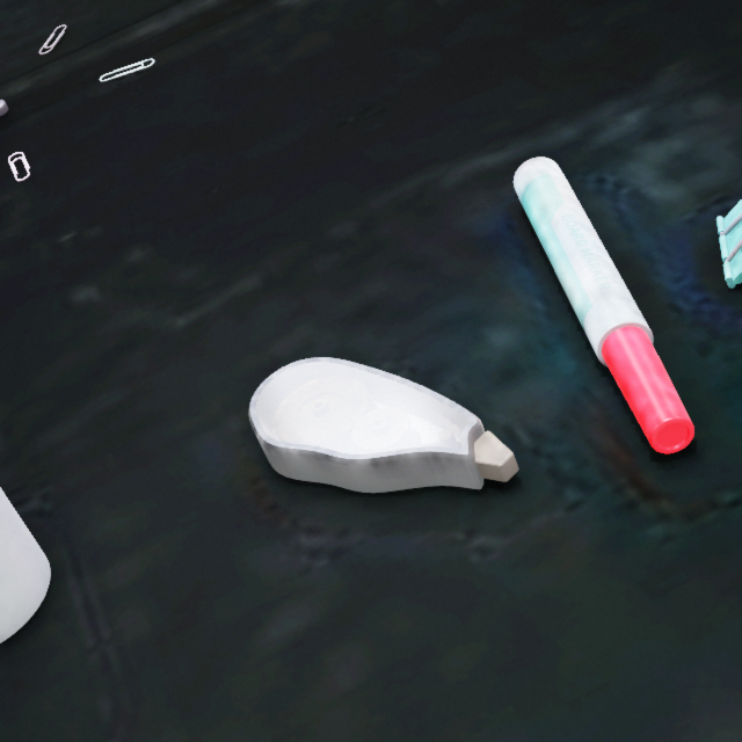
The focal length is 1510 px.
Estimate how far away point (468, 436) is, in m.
0.423
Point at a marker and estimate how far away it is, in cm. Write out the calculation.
Pixel: (597, 289)
Opposite edges: (554, 270), (602, 245)
Size in the image = sqrt((602 - 554)^2 + (270 - 245)^2) = 54 px
True size: about 1.7 cm
Depth = focal length * true size / size in the image = 1510 * 1.7 / 54 = 47.5 cm
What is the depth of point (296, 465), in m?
0.446
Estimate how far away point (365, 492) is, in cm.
43.8
